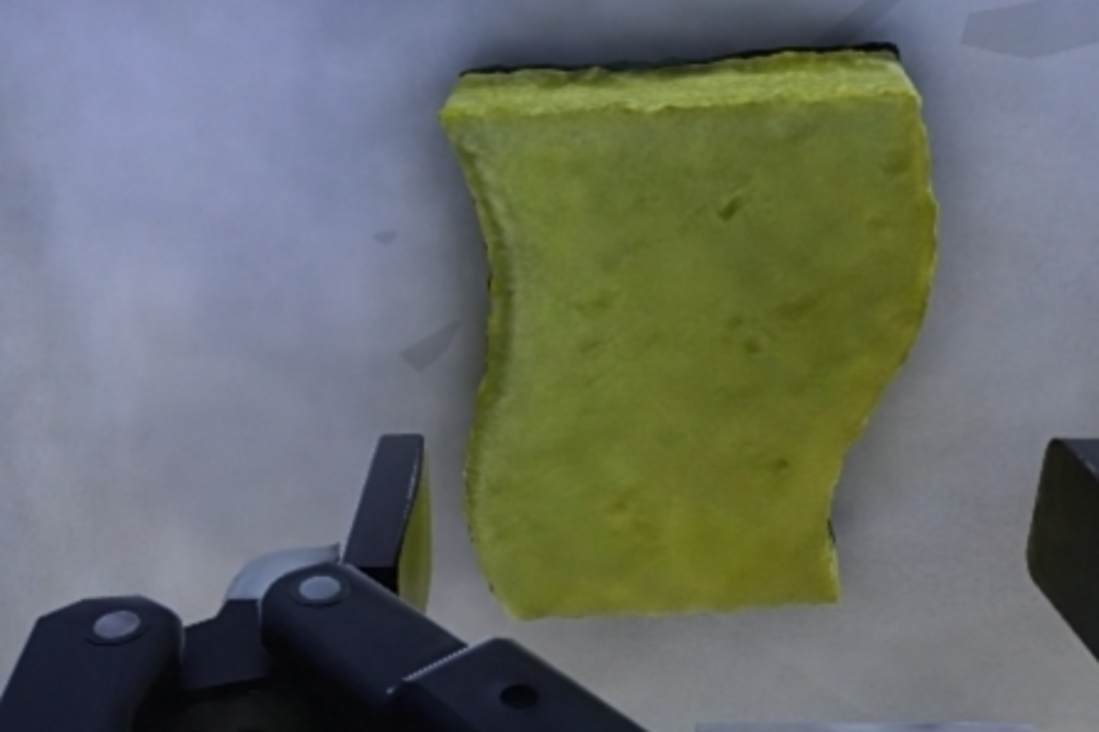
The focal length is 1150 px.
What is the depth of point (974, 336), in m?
0.220
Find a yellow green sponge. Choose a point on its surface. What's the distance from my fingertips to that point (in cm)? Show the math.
Where the fingertips would meet: pixel (717, 459), depth ≈ 17.3 cm
Yellow green sponge: pixel (792, 195), depth ≈ 17.4 cm
Ahead = object depth − fingertip depth = 17.4 − 17.3 = 0.1 cm
Right of the fingertips ≈ 1.2 cm
Down from the fingertips ≈ -4.0 cm
Distance = √(ahead² + right² + down²) = √(0.1² + 1.2² + (-4.0)²) = 4.2 cm
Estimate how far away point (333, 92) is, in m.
0.184
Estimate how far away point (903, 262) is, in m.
0.181
